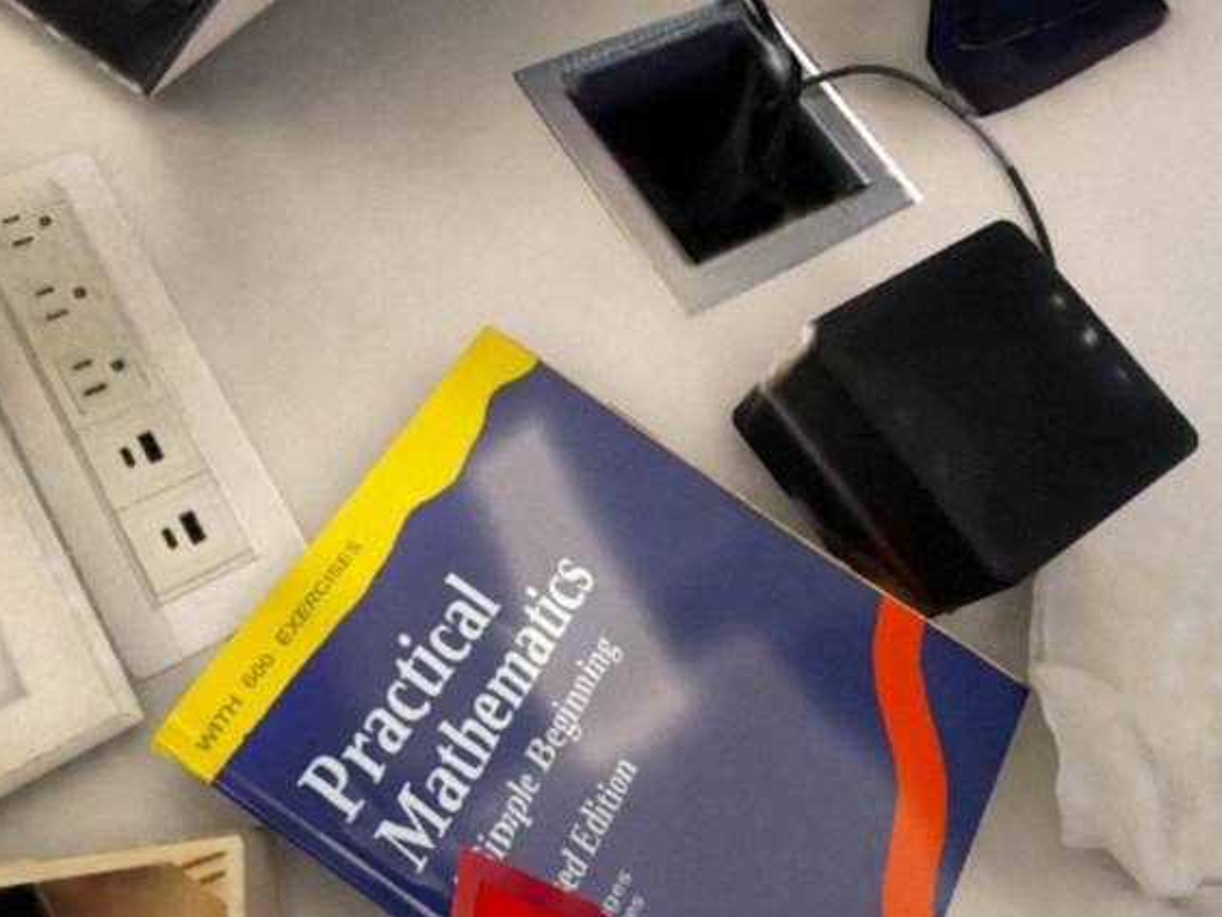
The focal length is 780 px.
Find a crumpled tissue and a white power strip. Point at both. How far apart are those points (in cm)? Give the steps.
Crumpled tissue: at (1123, 603), depth ≈ 33.9 cm
White power strip: at (178, 495), depth ≈ 30.4 cm
Gap across the image ≈ 39.9 cm
Depth gap = 33.9 − 30.4 = 3.5 cm
Total distance = √(gap across the image² + depth gap²) = √(39.9² + 3.5²) = 40.1 cm
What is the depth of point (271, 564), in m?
0.300
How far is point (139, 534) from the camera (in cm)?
29.7
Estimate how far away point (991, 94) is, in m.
0.439
